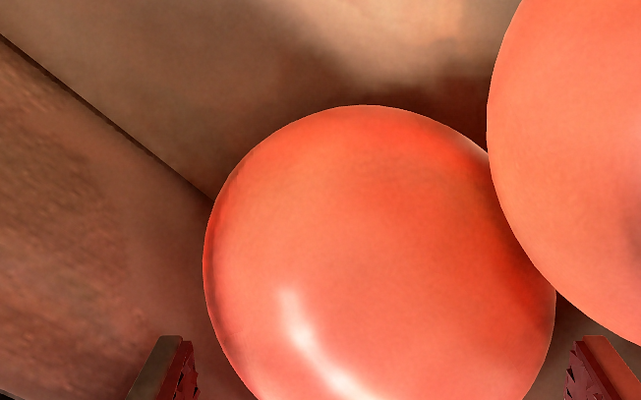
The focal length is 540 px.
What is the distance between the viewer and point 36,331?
122 mm

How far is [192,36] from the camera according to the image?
0.463ft

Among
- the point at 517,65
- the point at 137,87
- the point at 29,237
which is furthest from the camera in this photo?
the point at 137,87

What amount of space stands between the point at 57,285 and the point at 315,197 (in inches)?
2.70

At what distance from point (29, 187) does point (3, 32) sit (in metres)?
0.043

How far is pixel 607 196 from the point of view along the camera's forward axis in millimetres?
77

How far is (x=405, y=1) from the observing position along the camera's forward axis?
5.04 inches

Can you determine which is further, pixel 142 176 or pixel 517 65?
pixel 142 176

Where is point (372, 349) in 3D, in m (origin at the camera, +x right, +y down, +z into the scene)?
(0.010, 0.028, 0.104)

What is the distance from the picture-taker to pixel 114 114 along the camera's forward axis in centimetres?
16.1

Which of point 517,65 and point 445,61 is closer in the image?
point 517,65

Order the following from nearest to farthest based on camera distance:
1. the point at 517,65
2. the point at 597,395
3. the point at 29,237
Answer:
the point at 517,65, the point at 597,395, the point at 29,237

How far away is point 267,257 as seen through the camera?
0.108 metres

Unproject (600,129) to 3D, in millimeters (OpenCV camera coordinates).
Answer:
(39, -10, 75)

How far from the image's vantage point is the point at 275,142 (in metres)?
0.120

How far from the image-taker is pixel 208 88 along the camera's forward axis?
0.152m

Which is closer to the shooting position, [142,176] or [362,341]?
[362,341]

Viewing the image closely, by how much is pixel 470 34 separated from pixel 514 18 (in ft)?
0.120

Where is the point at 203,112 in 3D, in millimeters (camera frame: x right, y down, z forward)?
(-33, -25, 158)

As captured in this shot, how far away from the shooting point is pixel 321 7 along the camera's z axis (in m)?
0.132

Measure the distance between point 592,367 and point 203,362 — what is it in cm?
9.8

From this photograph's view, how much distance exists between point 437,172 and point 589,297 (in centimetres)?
3.6

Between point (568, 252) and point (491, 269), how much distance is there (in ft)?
0.061
